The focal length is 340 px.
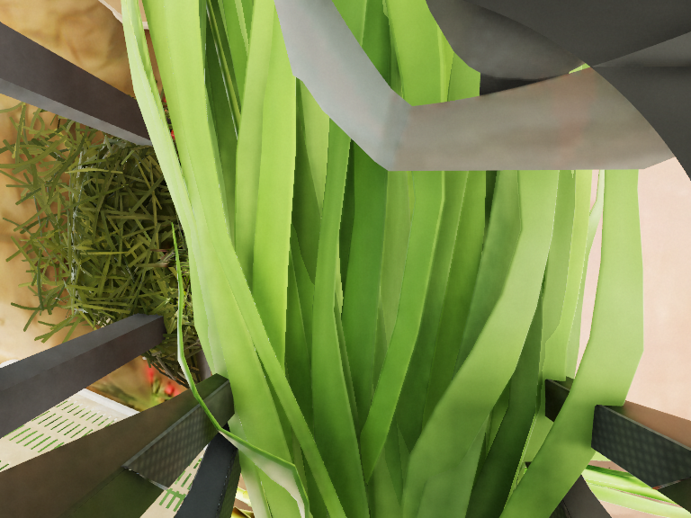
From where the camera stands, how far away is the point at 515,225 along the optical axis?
74mm

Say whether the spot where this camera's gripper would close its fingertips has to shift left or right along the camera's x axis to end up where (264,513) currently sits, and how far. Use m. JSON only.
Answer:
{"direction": "left", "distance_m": 0.031}

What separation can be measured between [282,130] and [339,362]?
0.051 meters

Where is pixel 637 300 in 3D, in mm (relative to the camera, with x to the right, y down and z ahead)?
(60, 9, 70)

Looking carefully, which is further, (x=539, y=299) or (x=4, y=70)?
(x=4, y=70)

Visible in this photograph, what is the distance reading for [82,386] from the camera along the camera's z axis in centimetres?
38.5

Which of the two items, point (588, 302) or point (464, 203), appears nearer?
point (464, 203)

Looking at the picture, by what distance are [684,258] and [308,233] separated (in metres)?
0.258

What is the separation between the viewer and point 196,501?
0.081 m

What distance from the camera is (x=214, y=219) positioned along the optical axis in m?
0.072

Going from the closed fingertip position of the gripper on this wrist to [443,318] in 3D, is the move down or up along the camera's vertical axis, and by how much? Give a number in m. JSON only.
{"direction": "up", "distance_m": 0.022}

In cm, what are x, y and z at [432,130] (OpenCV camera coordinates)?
(0.5, -0.7, 1.9)

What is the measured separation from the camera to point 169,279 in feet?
1.746

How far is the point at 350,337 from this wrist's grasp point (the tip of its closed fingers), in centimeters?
3.7

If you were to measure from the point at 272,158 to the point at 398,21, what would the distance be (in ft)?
0.124

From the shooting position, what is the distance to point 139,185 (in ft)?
1.684

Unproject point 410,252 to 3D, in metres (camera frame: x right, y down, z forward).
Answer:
(0.013, -0.001, 0.067)

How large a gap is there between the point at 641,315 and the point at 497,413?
0.039 meters

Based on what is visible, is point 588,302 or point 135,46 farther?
point 588,302

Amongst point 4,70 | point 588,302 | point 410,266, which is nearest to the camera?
point 410,266

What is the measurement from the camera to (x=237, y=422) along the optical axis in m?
0.088

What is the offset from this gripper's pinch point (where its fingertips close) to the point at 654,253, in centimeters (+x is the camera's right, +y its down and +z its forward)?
(18.2, -4.0, 10.5)

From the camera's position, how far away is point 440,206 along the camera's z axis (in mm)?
64

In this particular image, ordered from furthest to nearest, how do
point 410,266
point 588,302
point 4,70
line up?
point 4,70
point 588,302
point 410,266

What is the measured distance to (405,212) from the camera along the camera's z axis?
7.6cm

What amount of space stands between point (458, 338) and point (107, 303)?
0.601 metres

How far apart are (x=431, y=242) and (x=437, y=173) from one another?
13 mm
